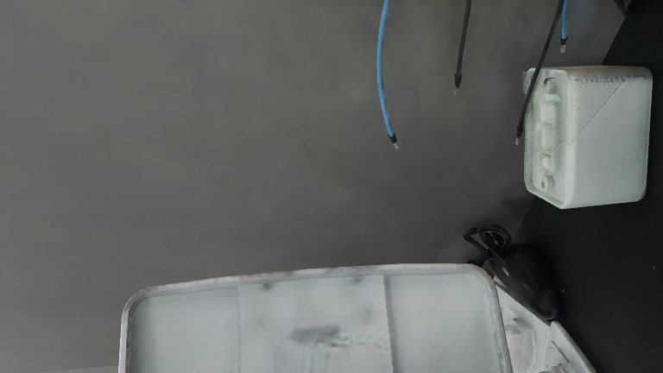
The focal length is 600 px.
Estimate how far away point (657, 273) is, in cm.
34.8
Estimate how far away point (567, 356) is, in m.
0.457
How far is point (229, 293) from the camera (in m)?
0.134
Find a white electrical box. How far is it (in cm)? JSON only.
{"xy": [571, 155], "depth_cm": 34.1}
